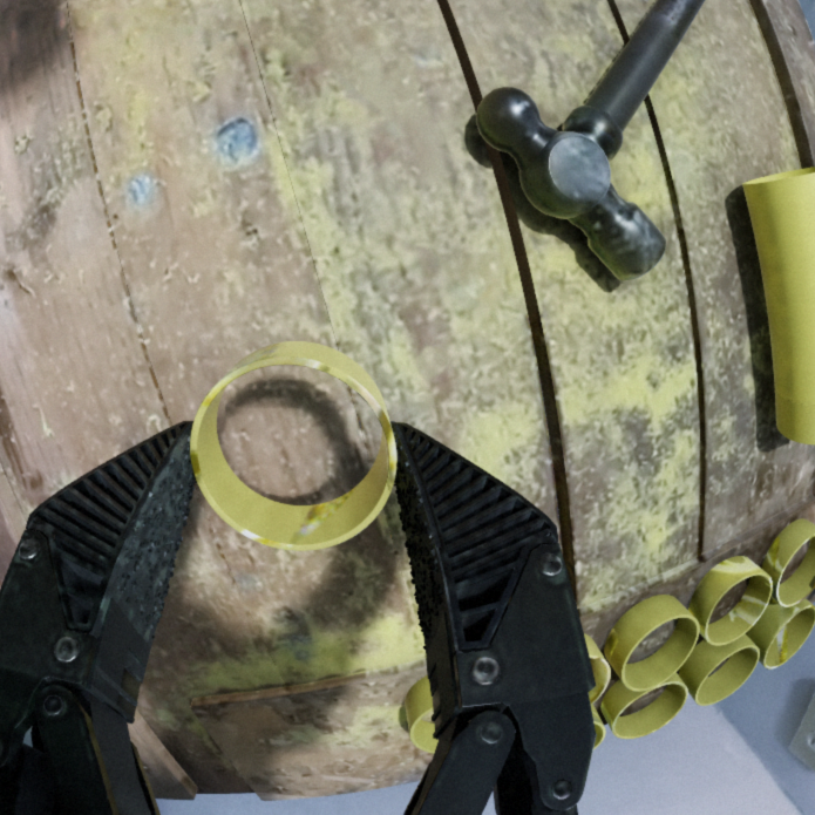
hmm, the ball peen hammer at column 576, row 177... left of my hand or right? Right
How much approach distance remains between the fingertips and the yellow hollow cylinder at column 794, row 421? 2.3 centimeters
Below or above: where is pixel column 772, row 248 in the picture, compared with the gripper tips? Above
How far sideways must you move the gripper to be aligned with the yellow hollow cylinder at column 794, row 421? 23.1 centimeters to the right
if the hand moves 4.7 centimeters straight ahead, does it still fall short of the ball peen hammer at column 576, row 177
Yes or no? Yes
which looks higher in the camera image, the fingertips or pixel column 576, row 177 Pixel column 576, row 177
